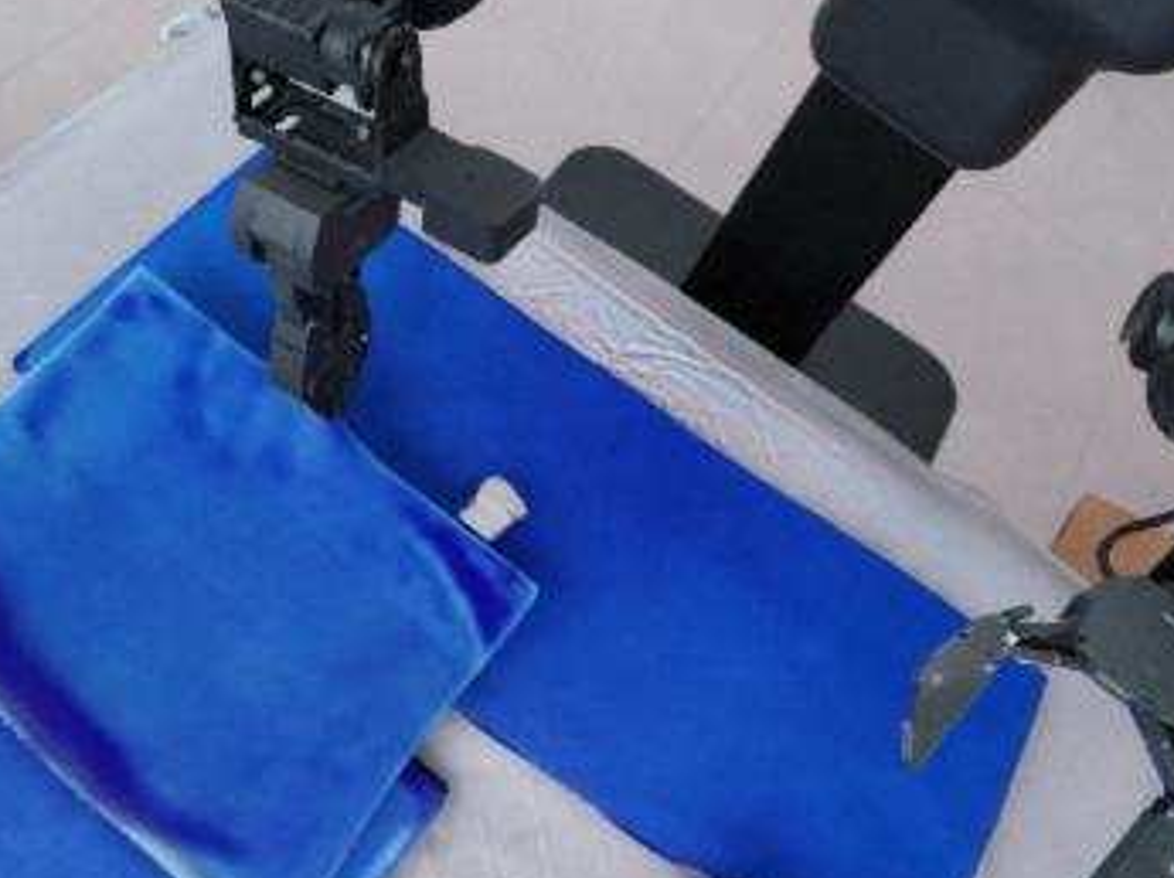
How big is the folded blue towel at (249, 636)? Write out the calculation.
Physical size ≈ 33.2 cm
Endpoints: (0, 399), (397, 776)
Apparent size = √((397 - 0)² + (776 - 399)²) = 547 px
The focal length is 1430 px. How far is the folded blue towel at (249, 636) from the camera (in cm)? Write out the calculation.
Distance = focal length × physical size / apparent size = 1430 × 33.2 / 547 = 86.8 cm
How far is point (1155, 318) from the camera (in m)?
1.028
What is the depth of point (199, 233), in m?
1.013
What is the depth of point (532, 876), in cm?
83.6
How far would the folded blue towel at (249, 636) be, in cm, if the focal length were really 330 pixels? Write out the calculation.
Distance = focal length × physical size / apparent size = 330 × 33.2 / 547 = 20.0 cm
